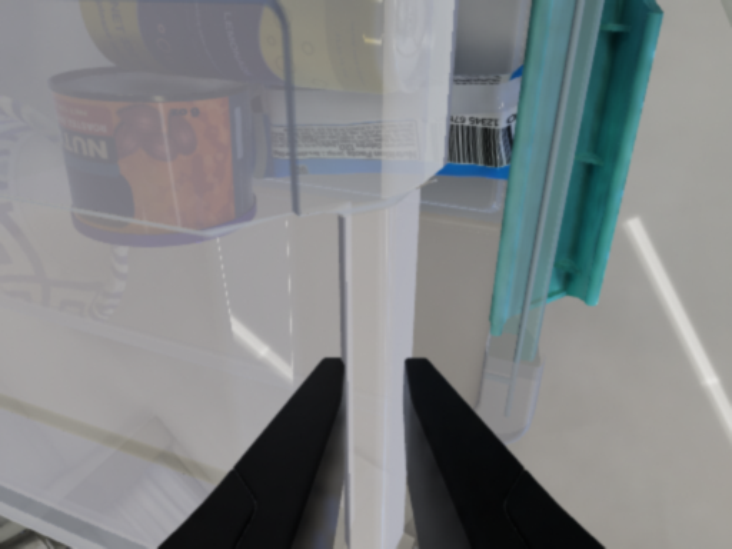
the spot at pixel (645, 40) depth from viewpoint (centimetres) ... 12.3
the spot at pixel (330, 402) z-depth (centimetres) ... 8.7
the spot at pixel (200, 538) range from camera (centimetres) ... 6.0
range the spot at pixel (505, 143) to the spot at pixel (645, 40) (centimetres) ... 10.8
